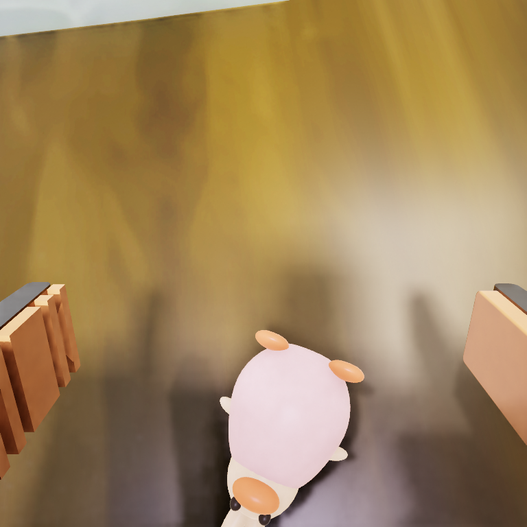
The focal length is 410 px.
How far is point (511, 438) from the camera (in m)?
0.105
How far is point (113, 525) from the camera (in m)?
0.103
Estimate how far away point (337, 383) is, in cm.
9.1
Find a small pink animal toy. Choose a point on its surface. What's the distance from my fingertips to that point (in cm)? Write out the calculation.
Where the fingertips would meet: at (271, 324), depth: about 7.2 cm
Small pink animal toy: at (296, 385), depth: about 8.7 cm
Forward = object depth - fingertip depth = 8.7 - 7.2 = 1.5 cm
Right of the fingertips: about 0.5 cm
Down from the fingertips: about 1.5 cm
Total distance = sqrt(forward^2 + right^2 + down^2) = sqrt(1.5^2 + 0.5^2 + 1.5^2) = 2.2 cm
